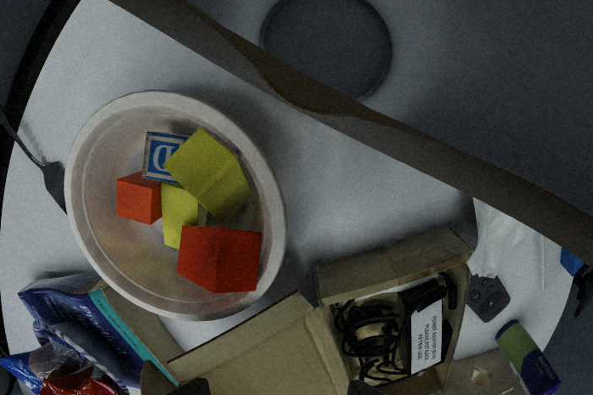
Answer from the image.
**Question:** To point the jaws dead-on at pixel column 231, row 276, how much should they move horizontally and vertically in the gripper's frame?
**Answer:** Left by 2.6 centimetres and up by 2.1 centimetres.

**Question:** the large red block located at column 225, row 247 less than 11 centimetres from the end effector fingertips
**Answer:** Yes.

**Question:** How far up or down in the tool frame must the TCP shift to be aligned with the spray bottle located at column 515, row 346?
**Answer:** Down by 14.6 centimetres.

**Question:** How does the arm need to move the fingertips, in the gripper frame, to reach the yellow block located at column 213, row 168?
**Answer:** Left by 3.2 centimetres, up by 7.9 centimetres and forward by 5.4 centimetres.

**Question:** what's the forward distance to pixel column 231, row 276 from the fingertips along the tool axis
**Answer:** ~6.1 centimetres.

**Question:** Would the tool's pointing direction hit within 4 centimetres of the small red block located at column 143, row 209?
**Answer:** No.

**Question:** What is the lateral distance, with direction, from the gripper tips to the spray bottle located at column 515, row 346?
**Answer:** Right by 33.0 centimetres.

